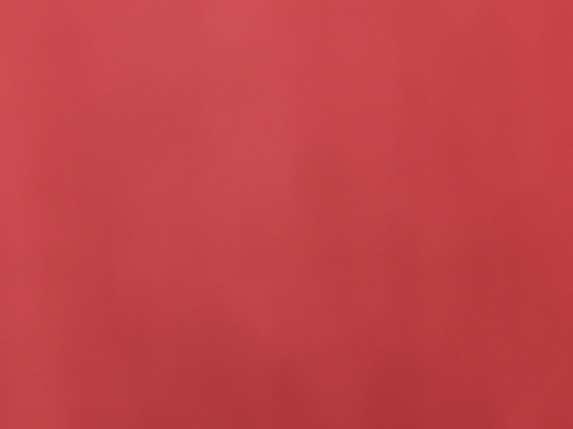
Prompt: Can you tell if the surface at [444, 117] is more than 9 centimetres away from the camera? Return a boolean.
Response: false

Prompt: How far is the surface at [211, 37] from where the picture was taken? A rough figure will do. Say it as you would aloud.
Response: four centimetres

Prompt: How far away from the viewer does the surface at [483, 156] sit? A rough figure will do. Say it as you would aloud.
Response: five centimetres

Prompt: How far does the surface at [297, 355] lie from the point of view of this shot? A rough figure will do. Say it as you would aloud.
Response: five centimetres

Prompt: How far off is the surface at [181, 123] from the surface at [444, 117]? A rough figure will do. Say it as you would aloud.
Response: one centimetre

